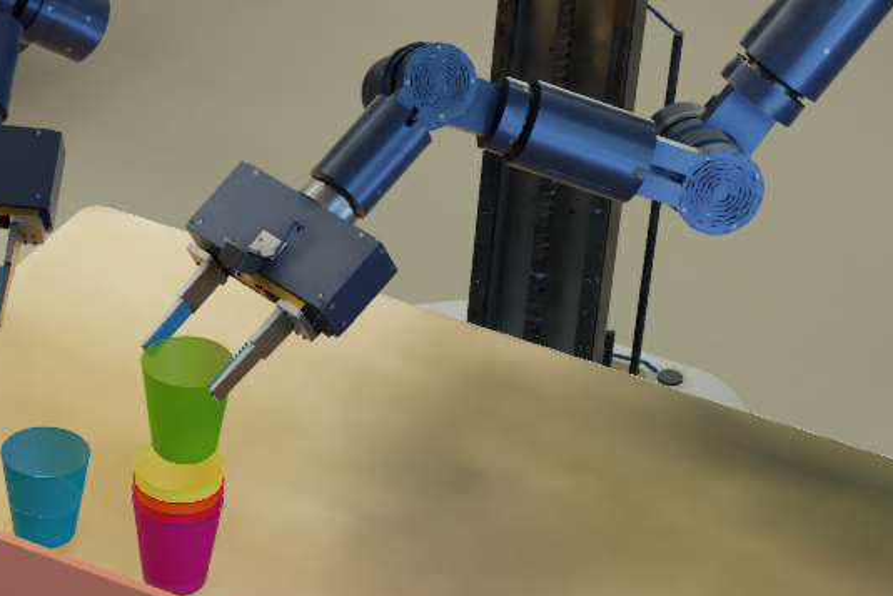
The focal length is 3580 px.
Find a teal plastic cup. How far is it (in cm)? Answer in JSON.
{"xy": [42, 491], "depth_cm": 294.6}
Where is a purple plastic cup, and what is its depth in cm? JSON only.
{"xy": [182, 565], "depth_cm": 291.9}
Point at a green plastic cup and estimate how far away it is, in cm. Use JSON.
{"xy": [167, 369], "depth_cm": 287.3}
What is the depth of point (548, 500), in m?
3.070
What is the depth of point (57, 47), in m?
3.083
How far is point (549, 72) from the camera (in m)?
3.529
